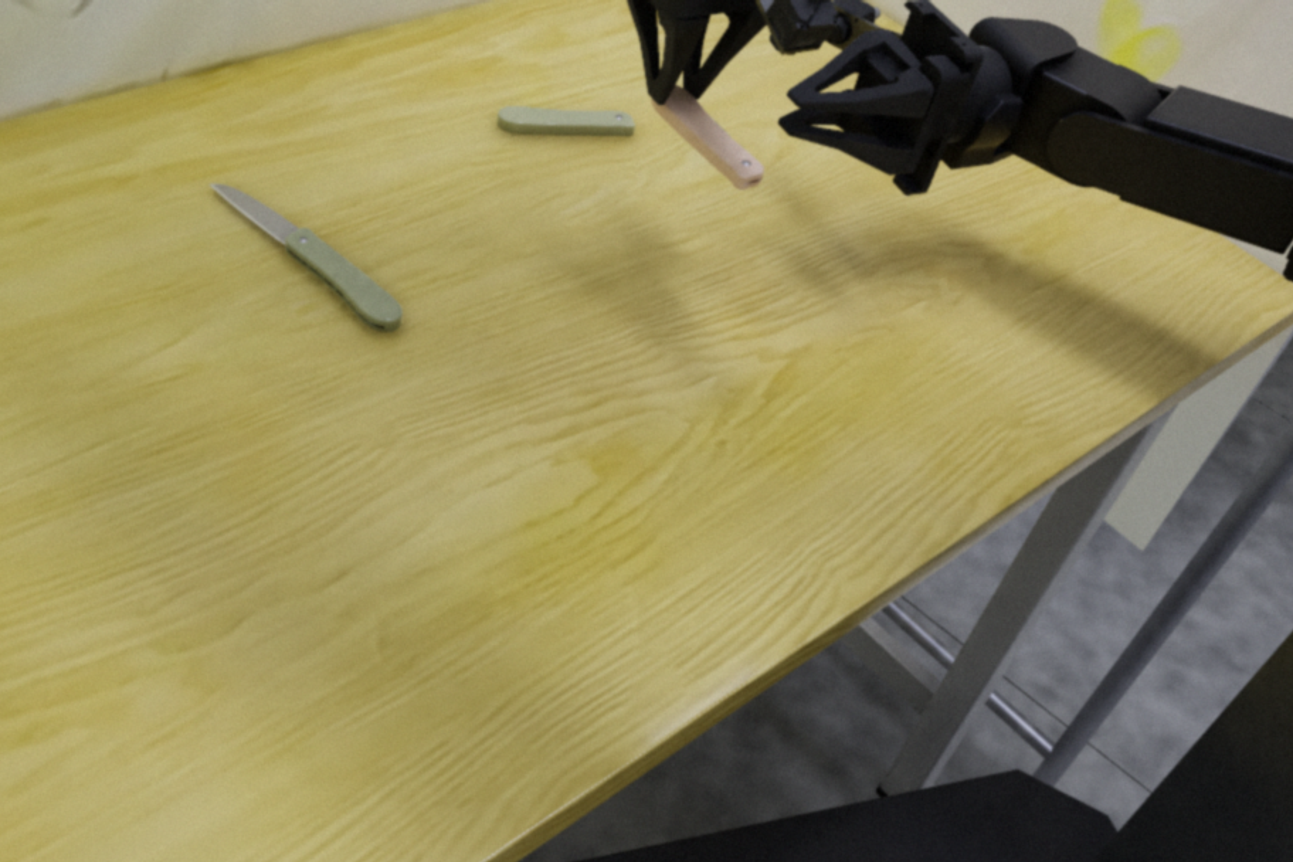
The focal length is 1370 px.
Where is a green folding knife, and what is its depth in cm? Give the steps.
Pixel: (581, 125)
Edges: (496, 119), (635, 125)
Apparent span = sqrt((635 - 496)**2 + (125 - 119)**2) = 139 px
True span ~ 10.2 cm
Distance = focal length * true span / apparent span = 1370 * 10.2 / 139 = 100.5 cm
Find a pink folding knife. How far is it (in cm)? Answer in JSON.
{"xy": [737, 159], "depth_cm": 78.4}
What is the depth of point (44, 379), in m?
0.741
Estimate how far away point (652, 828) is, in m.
1.446
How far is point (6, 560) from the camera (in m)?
0.655
